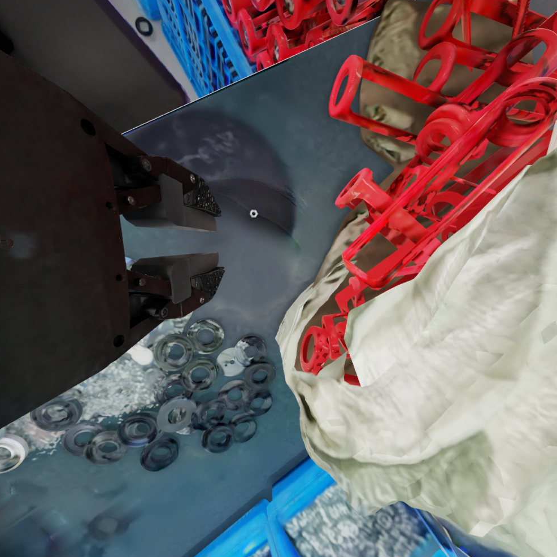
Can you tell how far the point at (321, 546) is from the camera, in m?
0.297 m
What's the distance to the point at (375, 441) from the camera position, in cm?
15.0 cm
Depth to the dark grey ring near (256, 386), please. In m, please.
0.297 m
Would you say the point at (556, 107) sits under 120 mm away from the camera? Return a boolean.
false
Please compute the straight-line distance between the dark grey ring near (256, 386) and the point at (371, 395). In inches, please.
6.9 in
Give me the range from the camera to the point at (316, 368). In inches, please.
8.5 in
